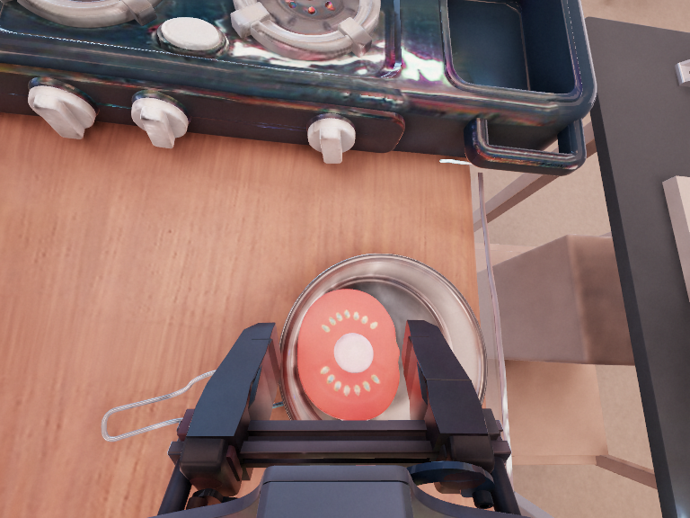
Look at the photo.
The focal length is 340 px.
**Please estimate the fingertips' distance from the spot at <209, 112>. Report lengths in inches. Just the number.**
5.4

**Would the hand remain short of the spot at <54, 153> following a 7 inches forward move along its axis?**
No

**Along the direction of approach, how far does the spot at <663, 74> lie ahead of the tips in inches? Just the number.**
8.7

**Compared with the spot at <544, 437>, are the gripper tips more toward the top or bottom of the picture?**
Top

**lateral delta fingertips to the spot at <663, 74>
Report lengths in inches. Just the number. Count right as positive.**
+10.3

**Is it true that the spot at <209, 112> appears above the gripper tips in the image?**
Yes

